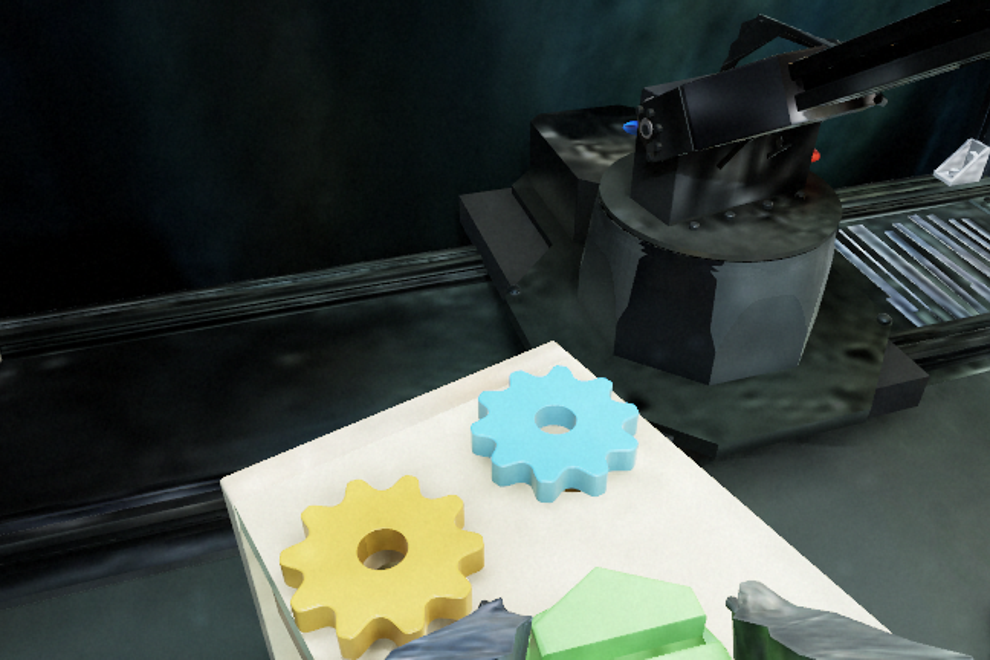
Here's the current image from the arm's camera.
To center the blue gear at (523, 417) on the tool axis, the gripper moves 0.012m to the left and 0.022m down.
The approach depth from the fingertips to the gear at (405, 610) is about 0.075m.
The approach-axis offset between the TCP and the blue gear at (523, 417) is 0.140m.
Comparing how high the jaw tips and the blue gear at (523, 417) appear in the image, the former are lower.
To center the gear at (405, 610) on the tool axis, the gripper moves 0.042m to the left and 0.048m down.
